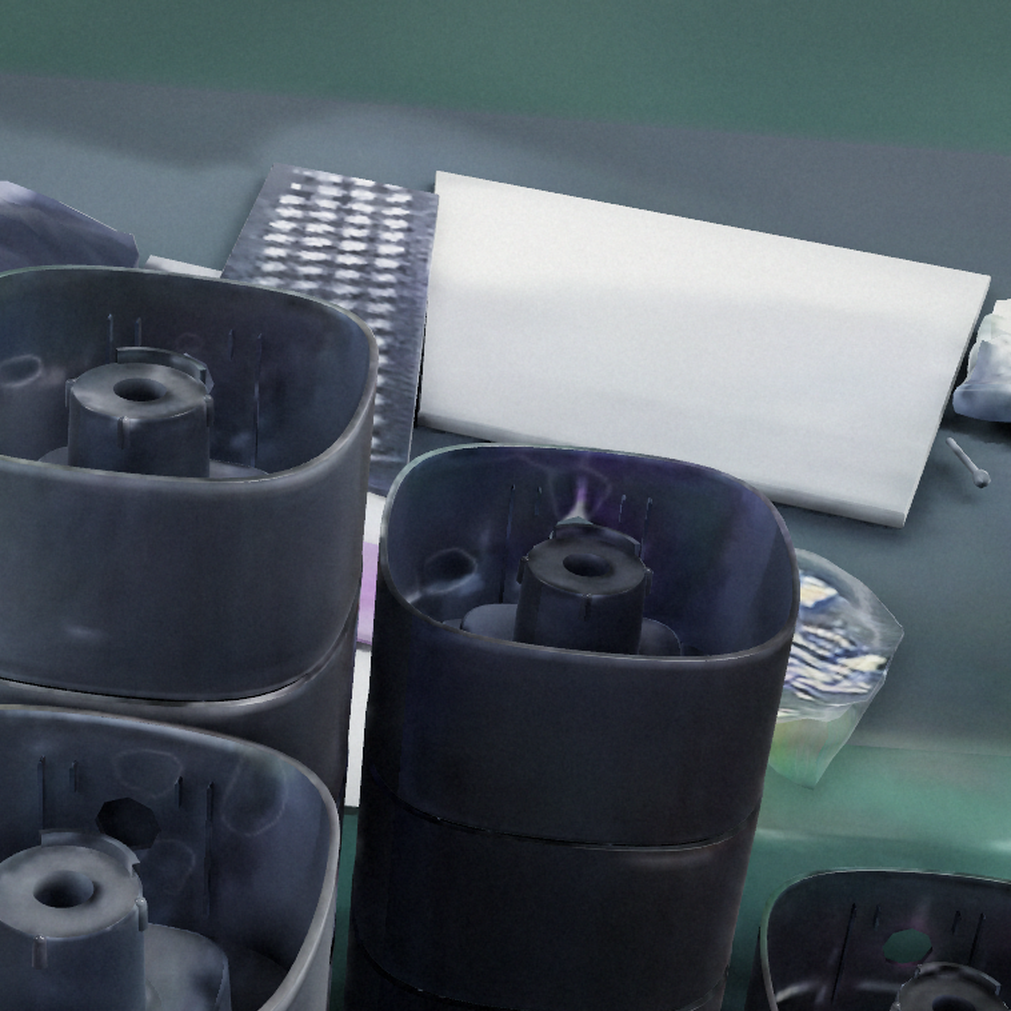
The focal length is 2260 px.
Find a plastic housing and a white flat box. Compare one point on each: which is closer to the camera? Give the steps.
Plastic housing: pixel (19, 470), depth ≈ 35.9 cm
White flat box: pixel (698, 348), depth ≈ 83.7 cm
Compare the depths: 35.9 < 83.7
Answer: plastic housing
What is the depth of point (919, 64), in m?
1.188
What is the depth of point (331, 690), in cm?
40.1
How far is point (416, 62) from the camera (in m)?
1.122
